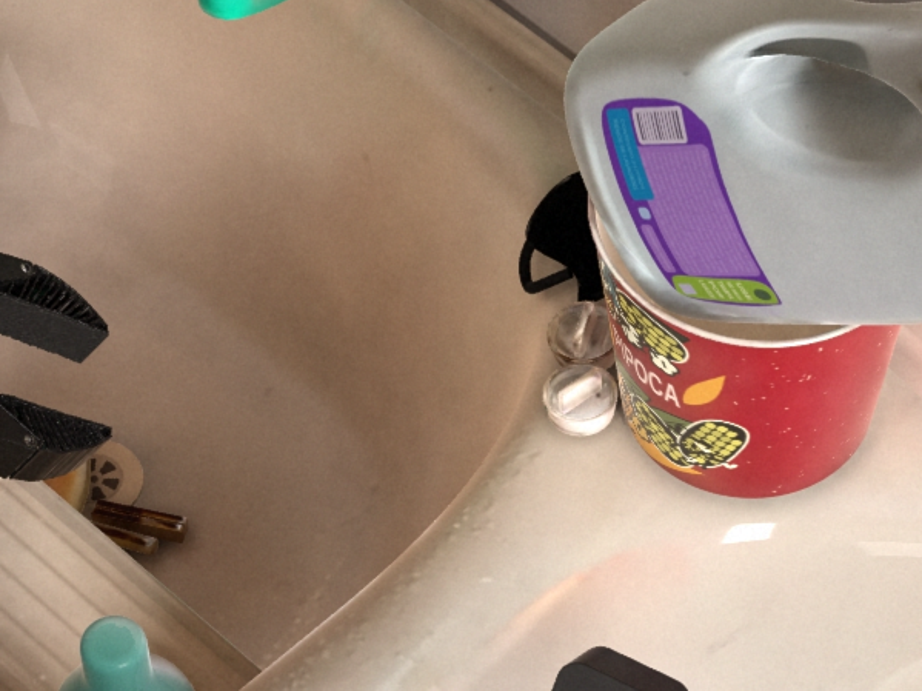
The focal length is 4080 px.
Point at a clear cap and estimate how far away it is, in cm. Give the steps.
Position in the image: (573, 394)
Edge pixels: (543, 400), (617, 400)
Span in pixels = 617 - 543 = 74 px
Actual span ≈ 3.7 cm
Depth = focal length · actual span / span in pixels = 4080 · 3.7 / 74 = 204.0 cm
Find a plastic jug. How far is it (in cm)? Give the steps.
Position in the image: (781, 203)
Edge pixels: (856, 1), (856, 324)
Span in pixels = 324 - 1 = 323 px
Actual span ≈ 14.7 cm
Depth = focal length · actual span / span in pixels = 4080 · 14.7 / 323 = 185.7 cm
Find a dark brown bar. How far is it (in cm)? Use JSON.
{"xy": [126, 533], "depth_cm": 228.2}
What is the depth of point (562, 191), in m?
2.104
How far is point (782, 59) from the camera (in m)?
1.820
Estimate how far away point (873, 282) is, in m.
1.800
